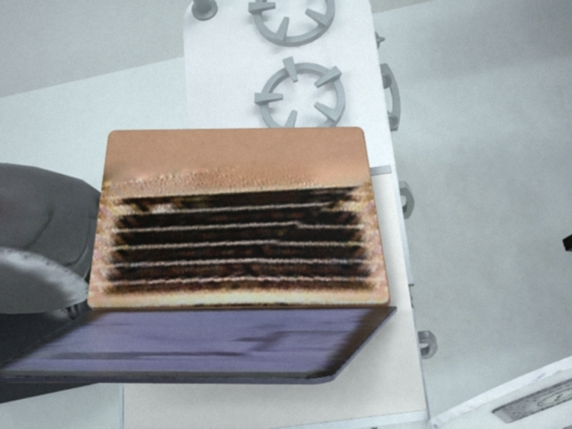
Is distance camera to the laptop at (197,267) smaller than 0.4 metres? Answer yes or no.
No
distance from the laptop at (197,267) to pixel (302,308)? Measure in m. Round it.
0.1
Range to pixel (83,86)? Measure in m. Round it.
2.0
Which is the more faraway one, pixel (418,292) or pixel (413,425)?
pixel (418,292)
